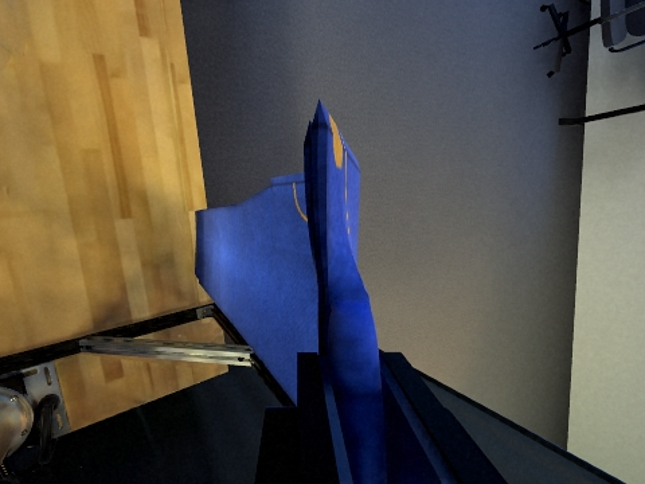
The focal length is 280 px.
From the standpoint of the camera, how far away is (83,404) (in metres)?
0.440

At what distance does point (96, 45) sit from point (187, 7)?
1049mm

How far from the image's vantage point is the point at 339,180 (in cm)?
8.3

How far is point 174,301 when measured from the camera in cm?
51.1

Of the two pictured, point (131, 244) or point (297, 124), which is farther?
point (297, 124)

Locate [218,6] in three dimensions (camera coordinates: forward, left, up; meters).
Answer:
(1.236, 0.478, 1.060)

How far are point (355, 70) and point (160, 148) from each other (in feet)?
5.171

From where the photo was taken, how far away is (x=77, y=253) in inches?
16.46

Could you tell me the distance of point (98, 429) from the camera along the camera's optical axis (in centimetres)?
85.5

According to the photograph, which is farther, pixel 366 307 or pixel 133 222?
pixel 133 222

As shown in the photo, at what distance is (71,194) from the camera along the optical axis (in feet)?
1.339

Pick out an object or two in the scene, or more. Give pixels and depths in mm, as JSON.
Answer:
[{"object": "denim trousers", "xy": [272, 246], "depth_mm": 221}]

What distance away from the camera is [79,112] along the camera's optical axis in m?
0.406

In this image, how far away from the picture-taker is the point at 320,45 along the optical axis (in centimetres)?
156.3

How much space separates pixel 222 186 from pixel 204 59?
21.91 inches

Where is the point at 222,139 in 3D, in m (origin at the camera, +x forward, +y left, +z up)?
(1.296, 0.481, 0.484)

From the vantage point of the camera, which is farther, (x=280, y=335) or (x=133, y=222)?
(x=133, y=222)

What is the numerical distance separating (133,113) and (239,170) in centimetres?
92.5
